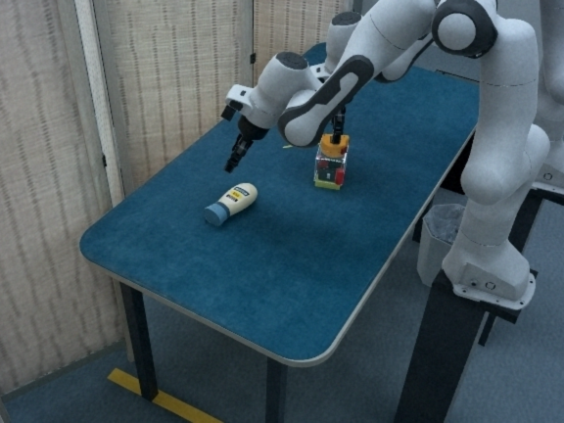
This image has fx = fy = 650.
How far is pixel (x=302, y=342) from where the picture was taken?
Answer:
~1.42 meters.
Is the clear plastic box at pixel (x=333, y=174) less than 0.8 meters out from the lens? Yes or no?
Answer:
No.
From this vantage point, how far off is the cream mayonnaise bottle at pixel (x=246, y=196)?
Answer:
~1.72 meters.
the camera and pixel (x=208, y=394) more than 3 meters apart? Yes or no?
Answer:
No.
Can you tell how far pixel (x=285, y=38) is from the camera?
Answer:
~2.54 meters.
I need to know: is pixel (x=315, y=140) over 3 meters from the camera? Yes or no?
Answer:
No.
